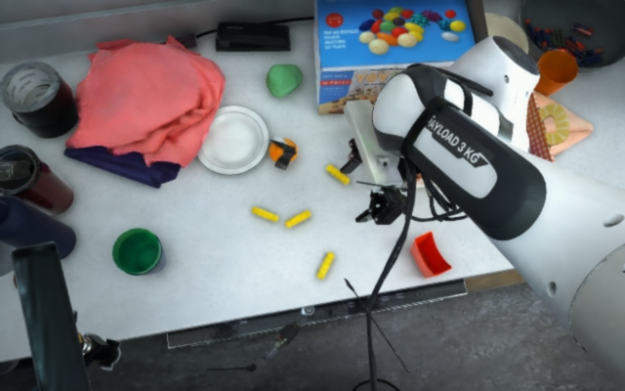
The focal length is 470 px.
Input: Along the viewing direction, how far away is the green cup at [132, 248]?
Output: 0.854 m.
Input: How far is the white plate at [229, 139] away from the orange fruit at [285, 152]?
Output: 0.134 m.
Input: Range to the orange cup at [566, 69]?
Output: 0.978 m.
Input: camera to point [610, 148] distance pls
Output: 0.982 m.
Input: Less than 2 m from the camera: is that where the white plate at [229, 139] is?
Output: Yes.
Input: Distance from the green cup at [132, 248] to the orange cup at [566, 69]?
Output: 0.936 m.
